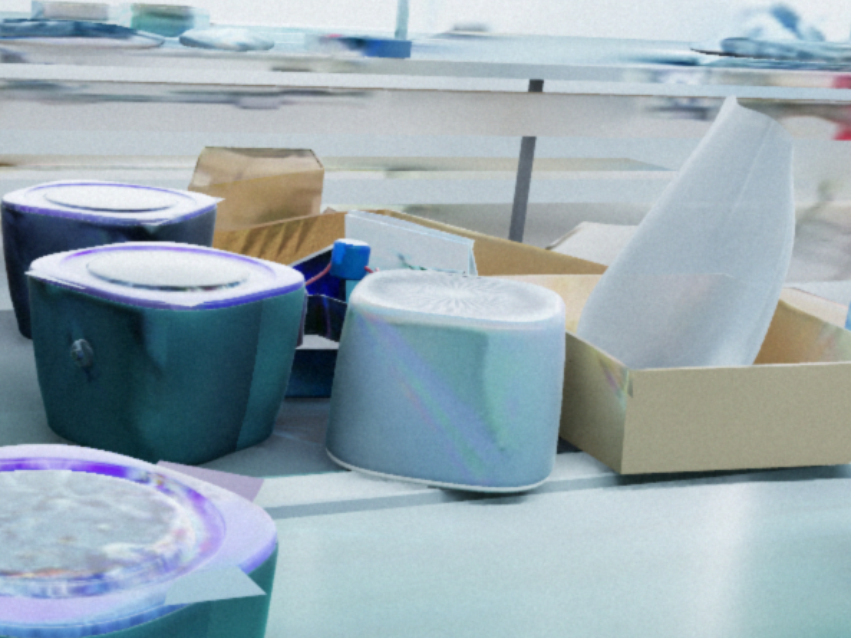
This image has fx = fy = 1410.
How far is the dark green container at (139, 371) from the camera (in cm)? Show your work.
Actual size ≈ 15.2 cm
Edges: (36, 368), (289, 376)
Apparent size = √((289 - 36)² + (376 - 368)²) = 253 px
Depth = focal length × actual size / apparent size = 1410 × 15.2 / 253 = 84.7 cm
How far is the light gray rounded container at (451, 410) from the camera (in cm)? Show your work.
Actual size ≈ 13.2 cm
Edges: (335, 365), (562, 390)
Apparent size = √((562 - 335)² + (390 - 365)²) = 228 px
Depth = focal length × actual size / apparent size = 1410 × 13.2 / 228 = 81.6 cm
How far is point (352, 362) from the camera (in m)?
0.820
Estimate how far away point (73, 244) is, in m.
1.001
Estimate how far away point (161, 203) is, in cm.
104.4
